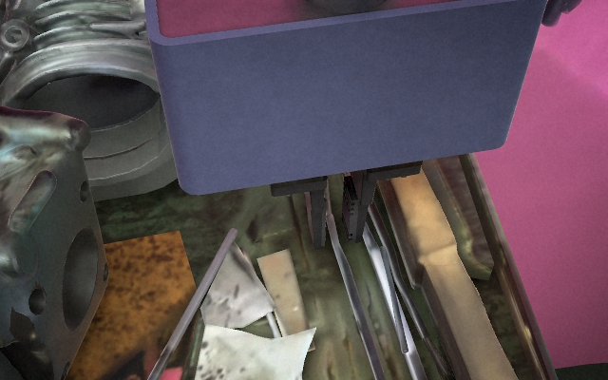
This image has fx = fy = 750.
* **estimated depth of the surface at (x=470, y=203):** 39.4 centimeters
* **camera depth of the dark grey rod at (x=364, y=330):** 36.7 centimeters
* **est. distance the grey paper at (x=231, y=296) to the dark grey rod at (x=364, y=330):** 7.0 centimeters
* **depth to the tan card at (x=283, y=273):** 39.1 centimeters
